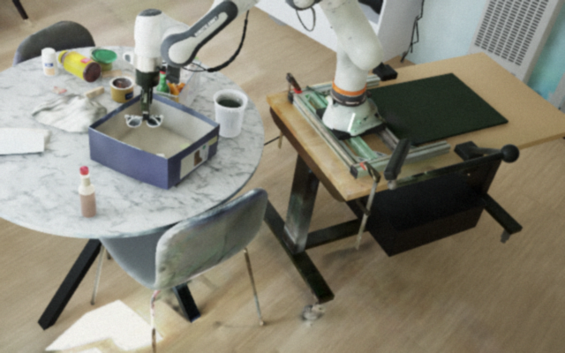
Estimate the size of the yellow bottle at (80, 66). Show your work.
Actual span ≈ 15.6 cm
Edge pixels: (61, 56), (99, 76)
Apparent span = √((99 − 61)² + (76 − 56)²) = 43 px
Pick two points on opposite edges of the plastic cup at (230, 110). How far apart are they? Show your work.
Actual span ≈ 16.7 cm
Edge pixels: (230, 89), (230, 137)
Apparent span = 137 − 89 = 48 px
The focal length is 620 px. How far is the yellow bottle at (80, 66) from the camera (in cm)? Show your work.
Depth = focal length × actual span / apparent span = 620 × 15.6 / 43 = 224.9 cm
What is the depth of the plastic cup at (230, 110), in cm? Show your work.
Depth = focal length × actual span / apparent span = 620 × 16.7 / 48 = 215.7 cm
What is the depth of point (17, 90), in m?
2.227
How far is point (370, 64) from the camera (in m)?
1.991
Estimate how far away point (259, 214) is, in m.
2.037
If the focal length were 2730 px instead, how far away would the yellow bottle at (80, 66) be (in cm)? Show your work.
Depth = focal length × actual span / apparent span = 2730 × 15.6 / 43 = 990.4 cm
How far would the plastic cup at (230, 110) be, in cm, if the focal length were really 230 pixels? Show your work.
Depth = focal length × actual span / apparent span = 230 × 16.7 / 48 = 80.0 cm
